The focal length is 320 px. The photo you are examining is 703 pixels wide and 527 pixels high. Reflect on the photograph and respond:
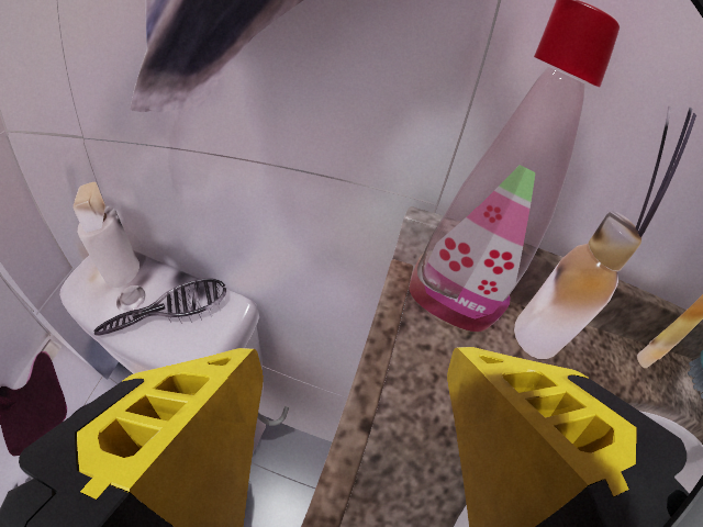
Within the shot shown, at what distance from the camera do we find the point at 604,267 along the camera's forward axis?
6.69 inches

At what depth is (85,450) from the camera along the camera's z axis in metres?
0.033

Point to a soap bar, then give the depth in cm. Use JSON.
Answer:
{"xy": [92, 200], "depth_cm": 32.6}

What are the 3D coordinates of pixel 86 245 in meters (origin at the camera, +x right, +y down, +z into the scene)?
(-0.383, -0.026, 0.352)

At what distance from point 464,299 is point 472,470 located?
6.61 inches

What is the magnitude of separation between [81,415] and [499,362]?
9.6 cm

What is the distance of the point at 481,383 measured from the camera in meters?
0.069

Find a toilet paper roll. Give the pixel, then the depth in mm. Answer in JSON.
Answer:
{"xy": [120, 251], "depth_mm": 396}

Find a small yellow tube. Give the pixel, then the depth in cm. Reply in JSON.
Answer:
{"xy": [649, 352], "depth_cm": 22.3}

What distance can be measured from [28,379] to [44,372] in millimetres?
113

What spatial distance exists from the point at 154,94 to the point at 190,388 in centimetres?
26.8

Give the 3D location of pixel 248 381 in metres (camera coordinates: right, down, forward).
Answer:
(-0.028, 0.033, 0.082)

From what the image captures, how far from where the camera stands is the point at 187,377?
0.069m

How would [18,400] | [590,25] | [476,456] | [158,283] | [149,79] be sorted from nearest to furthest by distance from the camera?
[476,456], [590,25], [149,79], [158,283], [18,400]

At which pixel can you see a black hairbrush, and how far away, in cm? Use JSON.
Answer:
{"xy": [154, 307], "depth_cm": 38.9}

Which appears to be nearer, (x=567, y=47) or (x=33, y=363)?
(x=567, y=47)

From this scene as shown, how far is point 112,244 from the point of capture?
377mm

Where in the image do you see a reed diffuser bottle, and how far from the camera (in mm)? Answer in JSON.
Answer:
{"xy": [554, 303], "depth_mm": 204}

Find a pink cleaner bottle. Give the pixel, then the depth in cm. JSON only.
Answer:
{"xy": [521, 170], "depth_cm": 15.5}

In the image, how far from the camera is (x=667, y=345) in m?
0.202

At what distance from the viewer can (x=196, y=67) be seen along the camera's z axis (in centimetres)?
20.2

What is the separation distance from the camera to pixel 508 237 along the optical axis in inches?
7.13

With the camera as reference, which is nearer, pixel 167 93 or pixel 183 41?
pixel 183 41
